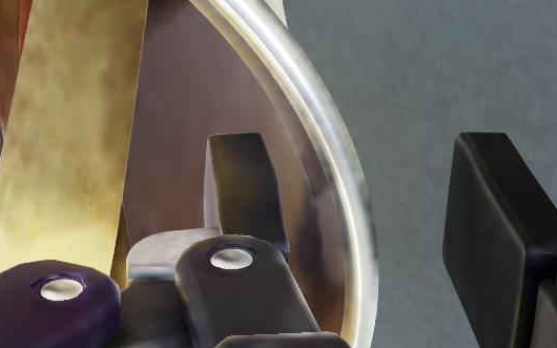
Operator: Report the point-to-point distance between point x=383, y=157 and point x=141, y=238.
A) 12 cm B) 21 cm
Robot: A)
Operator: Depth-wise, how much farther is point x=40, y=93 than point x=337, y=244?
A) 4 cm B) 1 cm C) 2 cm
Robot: A)
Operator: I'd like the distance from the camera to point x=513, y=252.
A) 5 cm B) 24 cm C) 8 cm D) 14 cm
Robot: D)
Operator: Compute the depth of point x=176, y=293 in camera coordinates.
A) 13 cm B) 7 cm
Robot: A)
